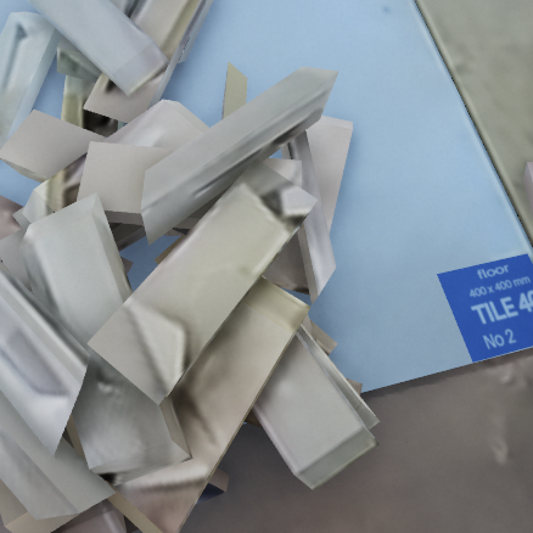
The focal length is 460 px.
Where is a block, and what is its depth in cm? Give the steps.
Position in the image: (234, 248)
Endpoints: (123, 374), (289, 180)
Apparent size = sqrt((289 - 123)^2 + (374 - 180)^2) = 255 px
Real size: about 9.2 cm
Distance from the camera = focal length * real size / apparent size = 460 * 9.2 / 255 = 16.6 cm
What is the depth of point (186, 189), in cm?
16.1
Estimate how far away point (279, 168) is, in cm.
19.3
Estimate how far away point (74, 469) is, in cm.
15.3
